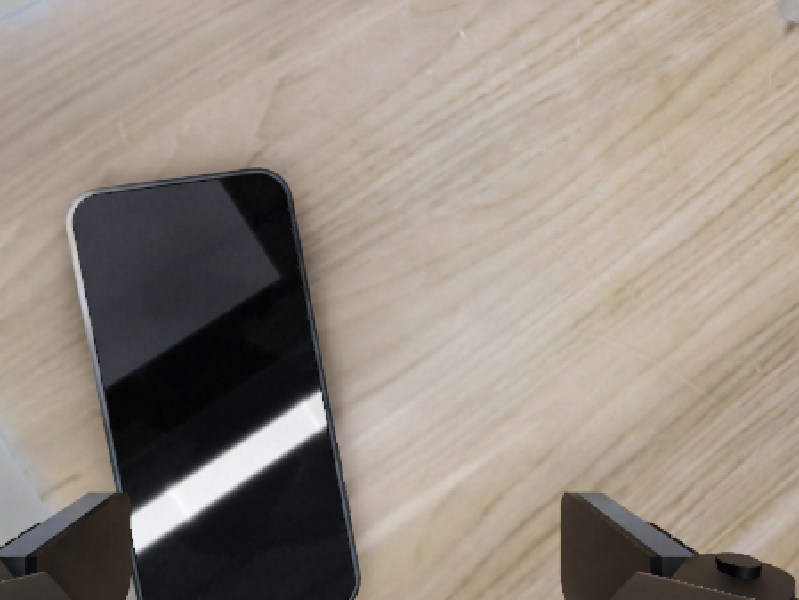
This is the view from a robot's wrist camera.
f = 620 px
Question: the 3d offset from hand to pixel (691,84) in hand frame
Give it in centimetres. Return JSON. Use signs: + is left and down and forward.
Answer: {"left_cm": -15.4, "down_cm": -15.1, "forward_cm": 15.1}

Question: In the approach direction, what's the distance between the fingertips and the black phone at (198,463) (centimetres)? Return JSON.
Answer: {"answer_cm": 8.9}

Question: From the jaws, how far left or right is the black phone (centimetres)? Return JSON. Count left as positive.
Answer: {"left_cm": 5.2}

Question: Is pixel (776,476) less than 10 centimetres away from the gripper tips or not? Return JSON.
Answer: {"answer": false}

